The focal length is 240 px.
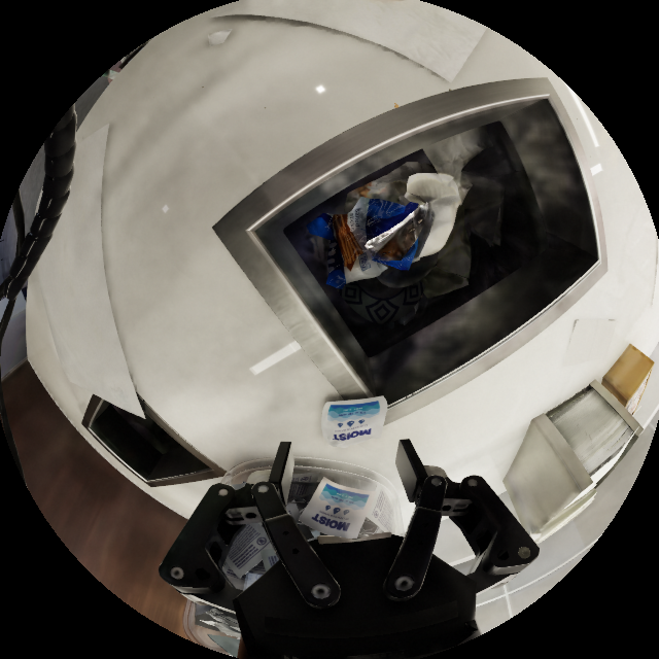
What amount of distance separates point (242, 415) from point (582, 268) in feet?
1.097

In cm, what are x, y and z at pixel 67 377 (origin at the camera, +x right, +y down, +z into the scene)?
(-38.7, 7.1, 18.4)

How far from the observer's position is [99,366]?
0.163 m

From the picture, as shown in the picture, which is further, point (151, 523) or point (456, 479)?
point (151, 523)

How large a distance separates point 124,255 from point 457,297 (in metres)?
0.518

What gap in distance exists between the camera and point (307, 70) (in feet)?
0.241

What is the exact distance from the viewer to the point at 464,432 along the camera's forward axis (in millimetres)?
186

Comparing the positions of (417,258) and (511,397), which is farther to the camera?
(417,258)

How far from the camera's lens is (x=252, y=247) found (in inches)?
4.73

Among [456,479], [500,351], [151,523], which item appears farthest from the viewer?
[151,523]

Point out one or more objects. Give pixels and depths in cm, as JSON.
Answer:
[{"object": "discarded snack bag", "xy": [360, 226], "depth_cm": 26.2}, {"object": "steel napkin holder", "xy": [542, 473], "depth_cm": 15.2}, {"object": "hand wipe packet", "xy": [335, 422], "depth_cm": 16.8}, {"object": "white paper sheet", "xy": [91, 351], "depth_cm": 15.7}, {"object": "flat rectangular sheet", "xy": [587, 337], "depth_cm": 13.7}]

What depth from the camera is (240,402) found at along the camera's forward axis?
0.559ft

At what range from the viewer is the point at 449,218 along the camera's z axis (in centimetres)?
24.6

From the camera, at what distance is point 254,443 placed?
193 mm

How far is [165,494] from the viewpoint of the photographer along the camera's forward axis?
0.306 metres

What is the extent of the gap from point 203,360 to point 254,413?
0.193ft

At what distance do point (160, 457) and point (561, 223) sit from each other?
72.7cm

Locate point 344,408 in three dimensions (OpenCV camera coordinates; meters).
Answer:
(0.011, 0.056, 0.161)
